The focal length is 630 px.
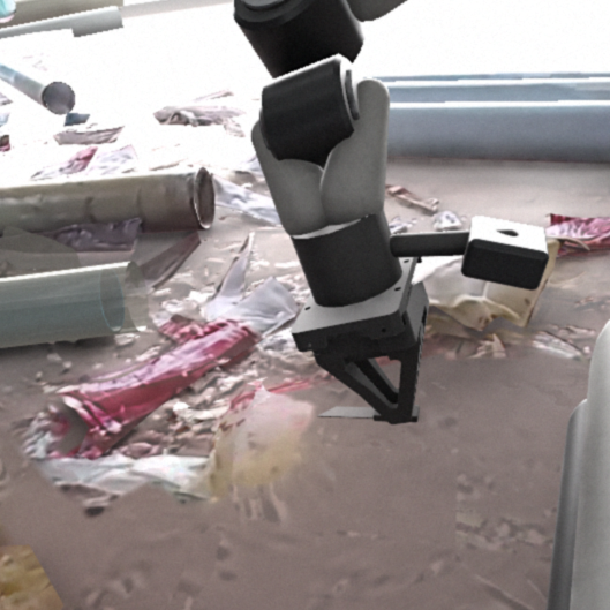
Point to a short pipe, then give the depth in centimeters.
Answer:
(32,81), 180.7 centimeters

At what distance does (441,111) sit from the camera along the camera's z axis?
1.06 metres

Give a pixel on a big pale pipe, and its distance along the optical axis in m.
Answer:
[582,138], 0.964 m

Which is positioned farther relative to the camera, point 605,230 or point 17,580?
point 605,230

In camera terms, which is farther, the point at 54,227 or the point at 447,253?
the point at 54,227

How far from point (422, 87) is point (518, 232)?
2.908ft

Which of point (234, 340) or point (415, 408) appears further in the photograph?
point (234, 340)

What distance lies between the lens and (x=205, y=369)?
64.8 centimetres

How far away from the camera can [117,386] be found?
0.65 meters

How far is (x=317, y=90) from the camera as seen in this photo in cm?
35.6

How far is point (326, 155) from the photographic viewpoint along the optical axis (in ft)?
1.22

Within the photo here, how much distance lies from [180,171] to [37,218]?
0.795 ft

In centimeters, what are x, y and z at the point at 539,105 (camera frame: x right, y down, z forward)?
(35.2, -29.8, 100.0)

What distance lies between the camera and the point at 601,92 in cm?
103.2

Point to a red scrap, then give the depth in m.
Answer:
[102, 409], 0.599 m

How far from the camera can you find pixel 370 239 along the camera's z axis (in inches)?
14.25

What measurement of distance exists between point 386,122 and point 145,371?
1.342 feet

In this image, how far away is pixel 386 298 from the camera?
36.3 centimetres

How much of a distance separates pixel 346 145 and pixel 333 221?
0.04m

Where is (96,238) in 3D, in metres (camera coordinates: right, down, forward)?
(-0.319, -0.101, 0.964)

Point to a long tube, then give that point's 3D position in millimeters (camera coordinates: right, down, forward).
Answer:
(29,305), at (-307, 0, 694)
